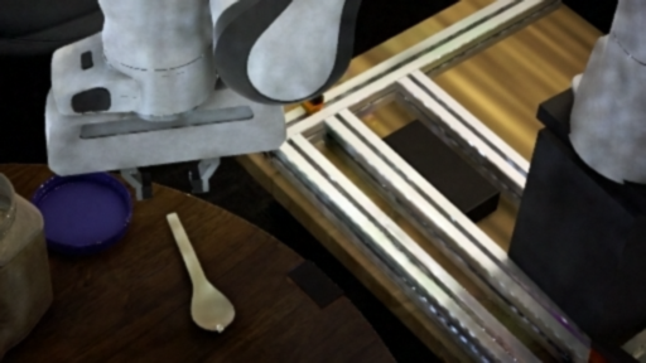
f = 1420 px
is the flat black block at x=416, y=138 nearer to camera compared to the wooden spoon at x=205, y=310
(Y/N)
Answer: N
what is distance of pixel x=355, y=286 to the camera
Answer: In camera coordinates, pixel x=355, y=286 has a depth of 2.65 m.
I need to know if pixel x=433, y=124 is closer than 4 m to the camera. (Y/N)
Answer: Y
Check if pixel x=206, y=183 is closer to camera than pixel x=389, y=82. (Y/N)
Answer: Y
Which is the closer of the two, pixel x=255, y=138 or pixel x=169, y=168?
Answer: Looking at pixel x=255, y=138 and pixel x=169, y=168, what sits nearer the lens is pixel x=255, y=138.
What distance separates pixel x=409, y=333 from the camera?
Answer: The image puts pixel x=409, y=333 at a depth of 2.59 m.
